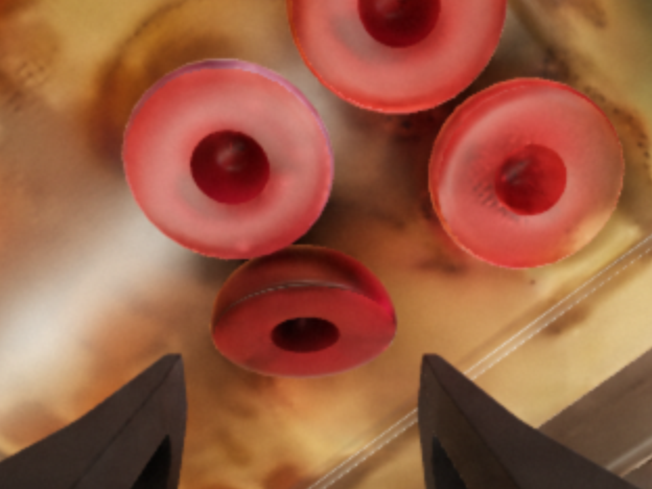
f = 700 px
| breadth of the red plum at pixel (220, 195) | 1.4 in. |
| the pitted plum at pixel (299, 320) - width | 1.3 in. |
